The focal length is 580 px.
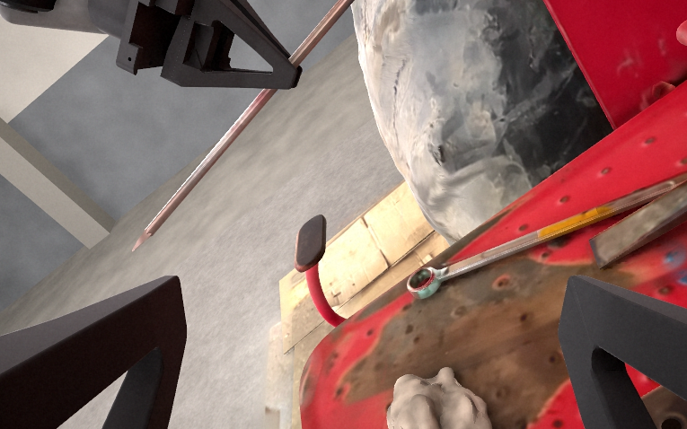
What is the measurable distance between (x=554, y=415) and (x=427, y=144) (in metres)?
0.385

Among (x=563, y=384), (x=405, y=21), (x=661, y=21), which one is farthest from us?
(x=405, y=21)

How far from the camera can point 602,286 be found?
0.318 ft

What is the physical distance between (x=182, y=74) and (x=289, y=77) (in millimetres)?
72

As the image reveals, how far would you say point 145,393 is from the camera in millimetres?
96

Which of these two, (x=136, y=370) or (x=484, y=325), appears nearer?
(x=136, y=370)

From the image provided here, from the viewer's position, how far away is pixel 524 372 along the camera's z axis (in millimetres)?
390

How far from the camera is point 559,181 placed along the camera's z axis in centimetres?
50.8

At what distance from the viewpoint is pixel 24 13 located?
1.298ft

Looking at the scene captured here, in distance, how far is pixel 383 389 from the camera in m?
0.461

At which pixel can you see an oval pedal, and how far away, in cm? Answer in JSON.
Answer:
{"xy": [310, 258], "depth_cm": 50.4}

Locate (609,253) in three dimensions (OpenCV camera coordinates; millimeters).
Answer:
(188, 28, 409)

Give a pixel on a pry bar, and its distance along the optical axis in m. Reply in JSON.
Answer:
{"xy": [615, 249], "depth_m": 0.406}

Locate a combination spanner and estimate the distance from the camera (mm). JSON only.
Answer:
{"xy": [646, 195], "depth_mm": 425}

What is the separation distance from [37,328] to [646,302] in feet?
0.276

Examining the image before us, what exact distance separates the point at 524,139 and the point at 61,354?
0.636m

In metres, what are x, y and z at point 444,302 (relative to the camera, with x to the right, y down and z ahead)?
(0.085, 0.074, 0.491)

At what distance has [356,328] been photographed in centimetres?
54.0

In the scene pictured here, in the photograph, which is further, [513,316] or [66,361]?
[513,316]

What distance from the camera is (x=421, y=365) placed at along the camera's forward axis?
45.4 centimetres
